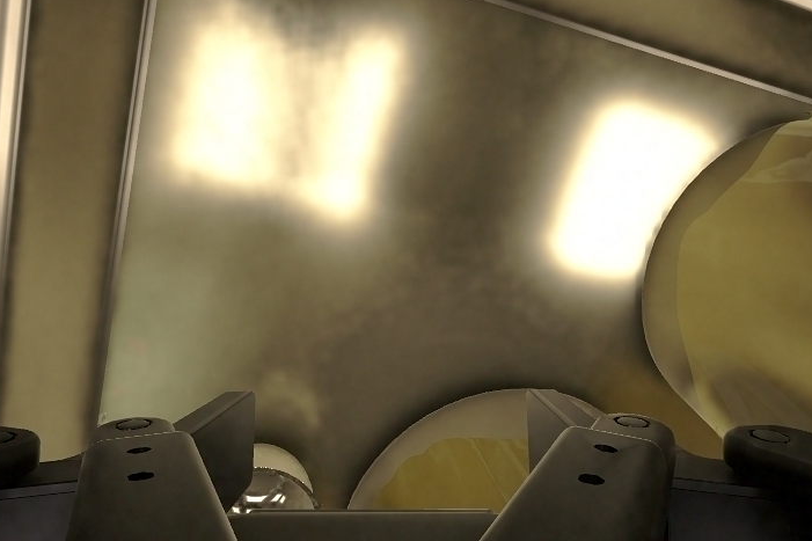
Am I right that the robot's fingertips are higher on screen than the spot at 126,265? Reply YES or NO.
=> NO
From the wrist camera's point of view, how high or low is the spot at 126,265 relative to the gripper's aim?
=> 4.3 cm up
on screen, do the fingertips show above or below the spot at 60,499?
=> above
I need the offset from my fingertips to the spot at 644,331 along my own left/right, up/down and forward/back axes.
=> 12.3 cm to the right; 1.1 cm up; 12.8 cm forward
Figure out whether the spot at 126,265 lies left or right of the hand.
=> left
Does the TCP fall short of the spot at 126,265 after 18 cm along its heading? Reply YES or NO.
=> NO
